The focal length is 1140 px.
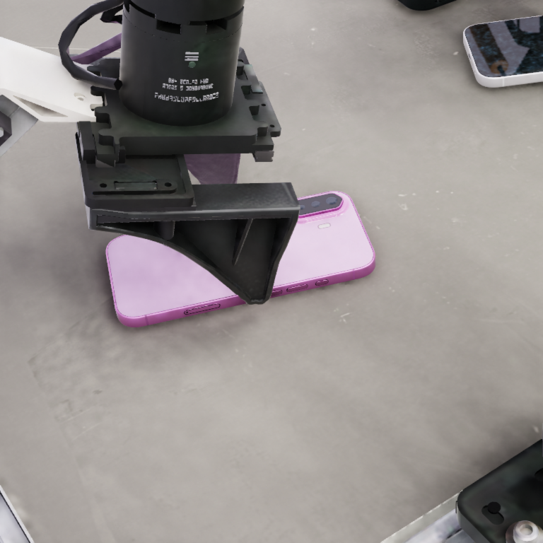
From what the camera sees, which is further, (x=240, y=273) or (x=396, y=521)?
(x=240, y=273)

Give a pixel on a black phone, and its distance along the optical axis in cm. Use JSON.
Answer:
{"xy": [513, 42], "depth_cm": 77.3}

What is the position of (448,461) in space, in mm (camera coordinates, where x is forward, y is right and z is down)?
(537, 83, 89)

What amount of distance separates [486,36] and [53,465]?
16.74 inches

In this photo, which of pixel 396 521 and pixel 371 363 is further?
pixel 371 363

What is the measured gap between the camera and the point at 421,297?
61.8cm

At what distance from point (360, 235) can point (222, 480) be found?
0.577ft

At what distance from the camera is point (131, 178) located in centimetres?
53.5

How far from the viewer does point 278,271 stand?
0.631 m

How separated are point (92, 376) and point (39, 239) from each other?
0.122 m

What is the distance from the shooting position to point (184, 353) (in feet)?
1.981

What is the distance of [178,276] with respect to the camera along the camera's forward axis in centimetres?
63.6

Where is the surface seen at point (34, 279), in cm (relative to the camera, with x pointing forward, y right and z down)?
(65.7, -13.6, 0.5)

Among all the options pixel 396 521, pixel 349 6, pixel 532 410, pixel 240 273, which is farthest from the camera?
pixel 349 6

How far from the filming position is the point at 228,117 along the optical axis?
0.563 meters

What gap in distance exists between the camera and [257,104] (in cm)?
57.6

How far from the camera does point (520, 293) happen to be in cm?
61.2

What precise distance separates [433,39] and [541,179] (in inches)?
6.71
